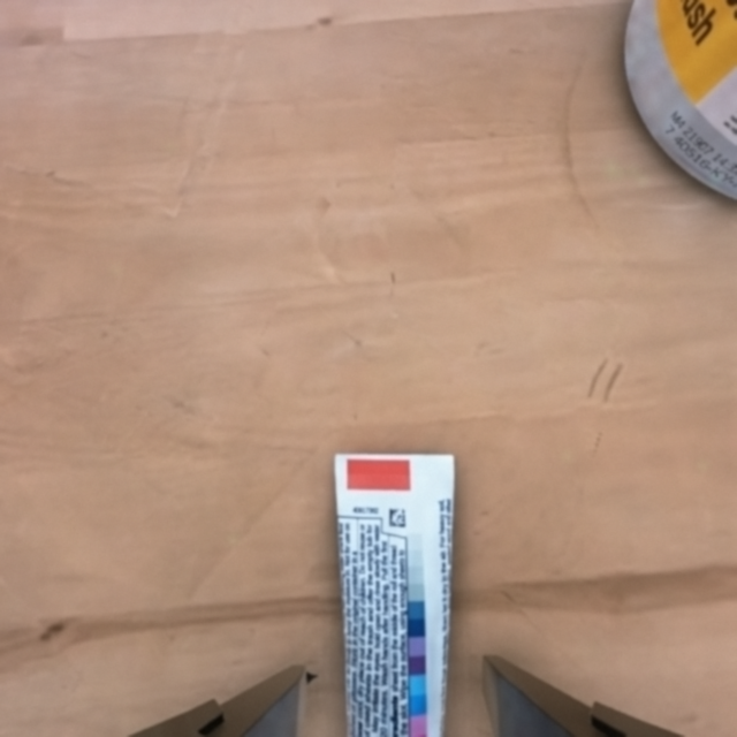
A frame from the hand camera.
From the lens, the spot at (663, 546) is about 12 cm away.
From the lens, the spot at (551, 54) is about 14 cm away.
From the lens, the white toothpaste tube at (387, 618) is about 10 cm away.
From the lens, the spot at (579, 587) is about 11 cm away.
